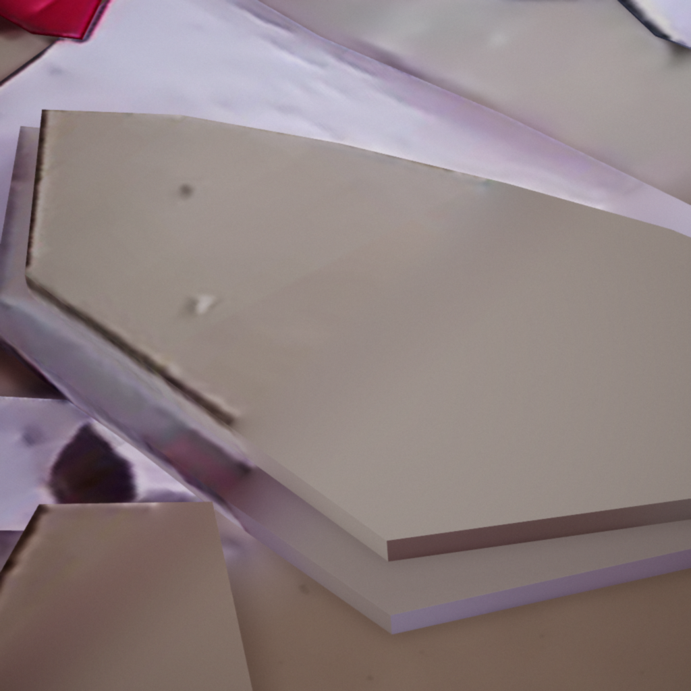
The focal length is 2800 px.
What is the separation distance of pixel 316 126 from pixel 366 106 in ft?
0.096

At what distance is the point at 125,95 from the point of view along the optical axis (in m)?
1.437

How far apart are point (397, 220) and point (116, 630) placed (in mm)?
262

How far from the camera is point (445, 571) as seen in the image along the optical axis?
122.4 centimetres

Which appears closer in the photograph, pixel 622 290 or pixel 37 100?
pixel 622 290

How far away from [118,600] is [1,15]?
400 millimetres

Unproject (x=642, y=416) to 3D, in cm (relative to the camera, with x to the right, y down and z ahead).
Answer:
(13.3, 3.2, 125.6)

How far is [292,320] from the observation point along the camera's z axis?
1.296 metres

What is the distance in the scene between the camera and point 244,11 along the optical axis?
1.475 meters

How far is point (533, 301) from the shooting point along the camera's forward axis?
1.300 metres

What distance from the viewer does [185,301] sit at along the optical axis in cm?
130.5

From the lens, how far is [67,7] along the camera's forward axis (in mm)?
1475

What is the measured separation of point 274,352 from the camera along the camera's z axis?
1.284 meters

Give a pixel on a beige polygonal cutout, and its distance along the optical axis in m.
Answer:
(409, 314), 1.297 m

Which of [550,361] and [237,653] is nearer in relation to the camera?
[237,653]

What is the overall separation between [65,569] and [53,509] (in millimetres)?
33

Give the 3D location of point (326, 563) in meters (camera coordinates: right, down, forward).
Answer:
(-0.008, 0.095, 1.228)

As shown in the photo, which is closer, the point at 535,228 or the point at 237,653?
the point at 237,653
